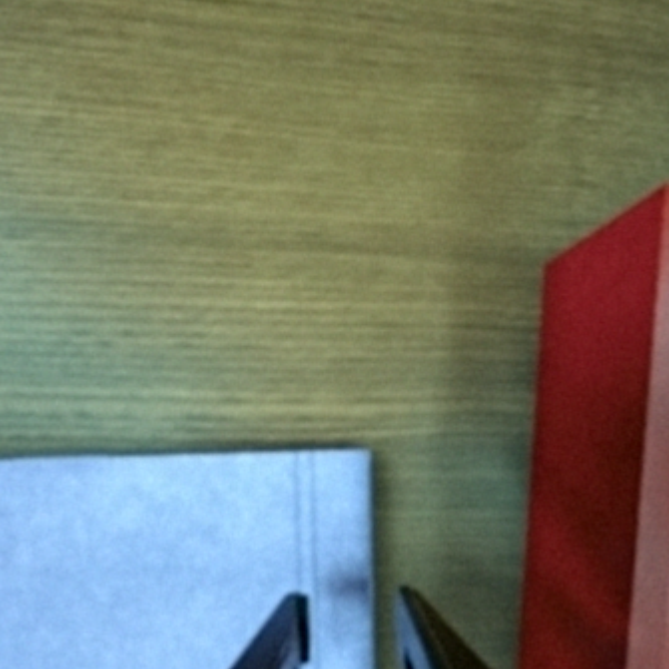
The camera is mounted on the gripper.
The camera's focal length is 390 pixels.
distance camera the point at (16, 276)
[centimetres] 11.0 cm
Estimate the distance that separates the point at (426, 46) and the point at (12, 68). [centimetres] 10.4 cm
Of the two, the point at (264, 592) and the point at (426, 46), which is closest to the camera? The point at (264, 592)
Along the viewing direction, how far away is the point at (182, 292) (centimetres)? 11.1 cm
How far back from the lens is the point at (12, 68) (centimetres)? 12.2 cm
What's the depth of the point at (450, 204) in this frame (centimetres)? 12.0 cm
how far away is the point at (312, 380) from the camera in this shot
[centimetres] 10.6 cm
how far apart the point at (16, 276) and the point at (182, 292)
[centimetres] 4.0 cm
